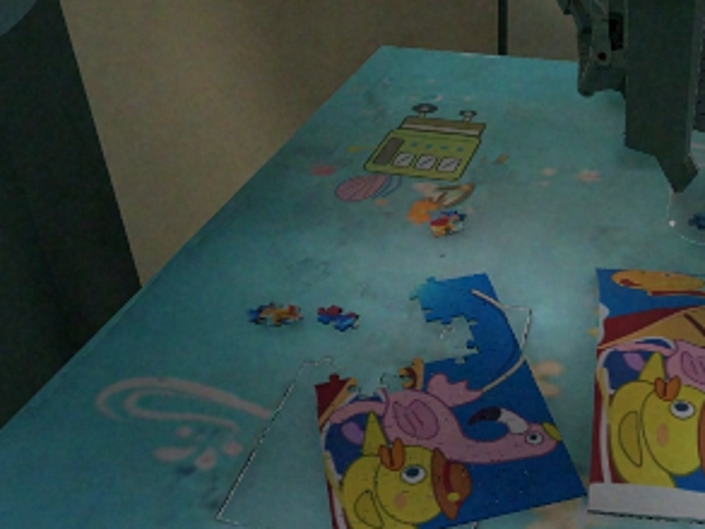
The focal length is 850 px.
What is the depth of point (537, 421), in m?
0.375
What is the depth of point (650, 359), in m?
0.380
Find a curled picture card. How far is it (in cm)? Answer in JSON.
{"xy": [670, 378], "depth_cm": 37.0}
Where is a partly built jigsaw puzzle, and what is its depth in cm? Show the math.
Pixel: (443, 424)
Edges: (320, 430), (535, 380)
Apparent size = √((535 - 320)² + (430 - 380)²) = 221 px
True size ≈ 10.1 cm
Distance from the camera = focal length · true size / apparent size = 850 · 10.1 / 221 = 38.8 cm
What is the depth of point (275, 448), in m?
0.372
